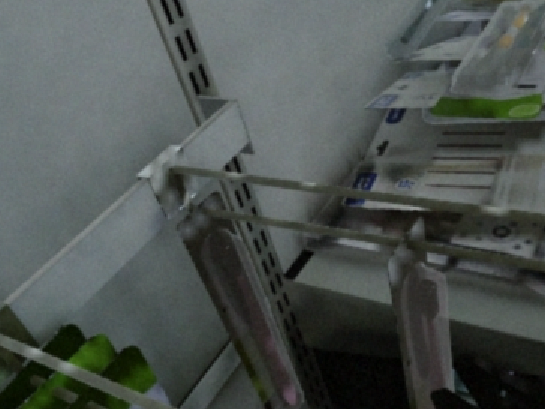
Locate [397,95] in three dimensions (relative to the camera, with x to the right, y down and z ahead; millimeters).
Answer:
(115, -99, 592)

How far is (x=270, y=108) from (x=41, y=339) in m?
0.267

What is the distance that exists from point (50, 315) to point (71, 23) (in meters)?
0.159

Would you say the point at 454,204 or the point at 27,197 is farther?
the point at 27,197

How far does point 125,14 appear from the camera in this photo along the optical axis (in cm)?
40.3

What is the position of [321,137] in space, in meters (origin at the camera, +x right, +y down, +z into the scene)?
(0.045, -0.061, 0.599)

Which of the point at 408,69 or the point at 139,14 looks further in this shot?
the point at 408,69

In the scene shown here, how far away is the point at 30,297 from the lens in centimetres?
33.4

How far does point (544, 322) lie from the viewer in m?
0.453

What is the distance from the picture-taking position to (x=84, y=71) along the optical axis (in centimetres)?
38.5

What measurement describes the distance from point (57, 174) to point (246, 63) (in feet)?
0.591

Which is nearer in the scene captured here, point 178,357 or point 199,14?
point 199,14

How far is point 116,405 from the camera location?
0.311m

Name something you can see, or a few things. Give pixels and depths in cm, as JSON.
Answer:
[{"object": "wire hook", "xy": [169, 182], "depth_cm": 39.9}, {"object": "hanging slim pack", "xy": [270, 370], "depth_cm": 47.7}]

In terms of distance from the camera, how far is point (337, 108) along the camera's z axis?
615 millimetres

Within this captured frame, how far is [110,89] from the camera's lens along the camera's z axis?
0.401 metres

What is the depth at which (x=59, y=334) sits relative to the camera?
1.099 ft

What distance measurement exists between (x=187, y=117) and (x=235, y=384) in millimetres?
232
